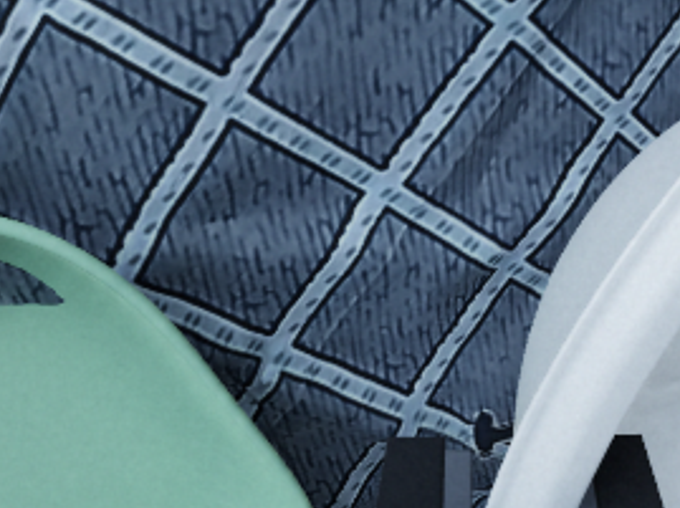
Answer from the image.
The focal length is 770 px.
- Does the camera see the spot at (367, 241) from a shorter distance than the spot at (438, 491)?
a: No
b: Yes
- a
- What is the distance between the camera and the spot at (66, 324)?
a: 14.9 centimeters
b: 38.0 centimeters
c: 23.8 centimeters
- a
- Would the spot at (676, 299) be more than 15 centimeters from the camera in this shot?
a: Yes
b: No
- b
